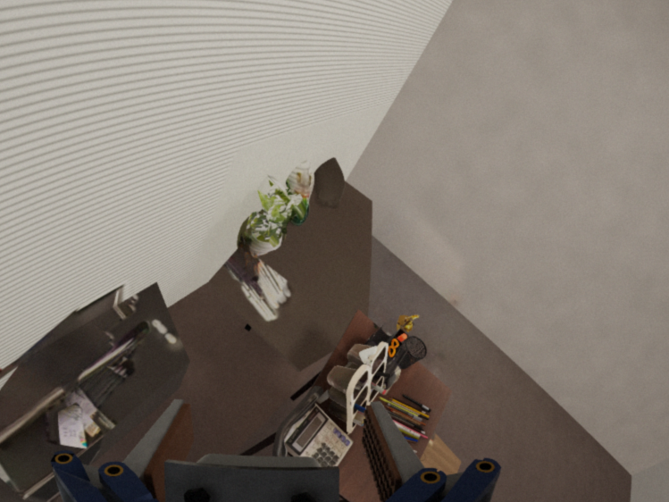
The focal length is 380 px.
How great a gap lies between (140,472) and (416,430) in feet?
3.964

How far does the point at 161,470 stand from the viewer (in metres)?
0.104

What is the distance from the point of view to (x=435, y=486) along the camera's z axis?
0.093m

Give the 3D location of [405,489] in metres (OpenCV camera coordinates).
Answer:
(0.022, 0.068, 0.092)

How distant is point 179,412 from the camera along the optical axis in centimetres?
13.9

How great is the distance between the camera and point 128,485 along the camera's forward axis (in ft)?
0.269

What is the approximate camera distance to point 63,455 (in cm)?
8.6

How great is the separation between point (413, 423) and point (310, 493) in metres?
1.247

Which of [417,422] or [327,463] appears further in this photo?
[417,422]

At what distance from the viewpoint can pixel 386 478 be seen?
0.114 meters

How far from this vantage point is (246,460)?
6.2 centimetres

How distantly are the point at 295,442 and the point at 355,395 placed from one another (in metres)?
0.202

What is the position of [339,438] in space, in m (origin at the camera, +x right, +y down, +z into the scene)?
(0.026, 0.533, 0.995)

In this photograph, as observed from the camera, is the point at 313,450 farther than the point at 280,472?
Yes

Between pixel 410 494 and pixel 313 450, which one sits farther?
pixel 313 450

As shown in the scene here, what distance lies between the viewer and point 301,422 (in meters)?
0.956
